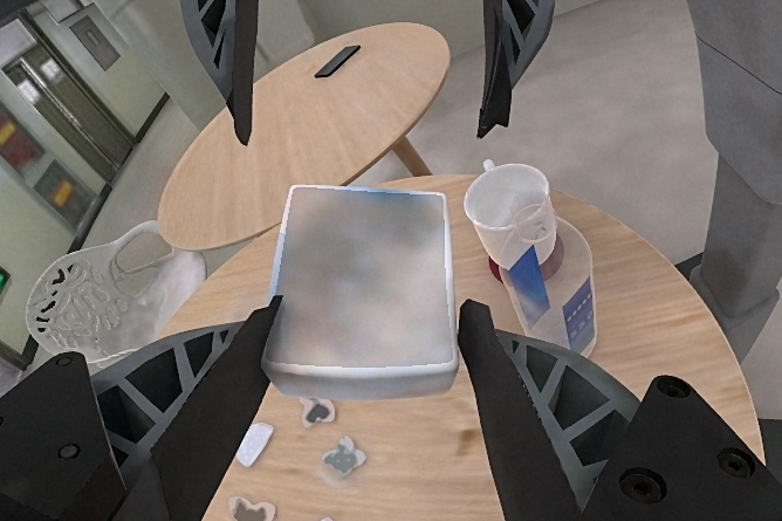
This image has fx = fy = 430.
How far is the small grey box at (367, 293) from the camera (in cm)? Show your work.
True size ~ 5.0 cm
Opposite edges: (269, 289), (455, 298)
Size in the image = sqrt((455 - 269)**2 + (298 - 289)**2) = 186 px
Distance = focal length * true size / size in the image = 430 * 5.0 / 186 = 11.6 cm
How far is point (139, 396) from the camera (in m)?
0.06
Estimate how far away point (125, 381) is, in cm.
6.6
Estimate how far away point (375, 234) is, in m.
0.13
